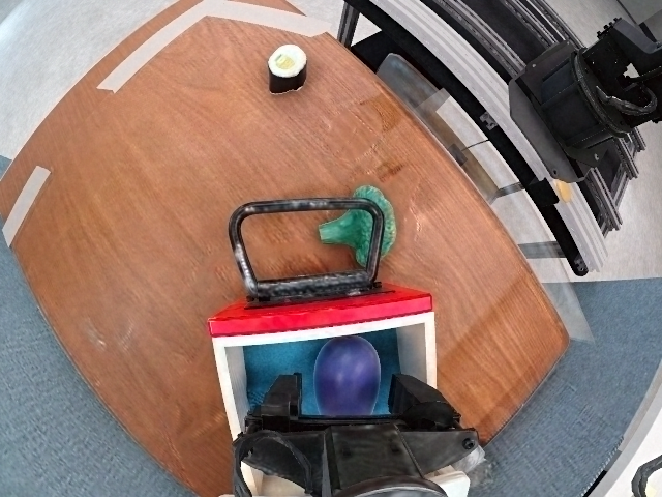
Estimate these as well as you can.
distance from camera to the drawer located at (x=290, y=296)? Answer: approx. 17.0 centimetres
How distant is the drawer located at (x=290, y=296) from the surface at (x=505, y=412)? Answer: approx. 25.5 centimetres
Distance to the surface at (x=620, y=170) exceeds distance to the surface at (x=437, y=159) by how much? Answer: approx. 7.8 centimetres
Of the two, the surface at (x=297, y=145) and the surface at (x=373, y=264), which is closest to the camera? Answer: the surface at (x=373, y=264)
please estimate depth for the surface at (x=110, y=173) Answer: approx. 20.7 centimetres
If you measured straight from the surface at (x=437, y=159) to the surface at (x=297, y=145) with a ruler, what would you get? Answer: approx. 11.9 centimetres
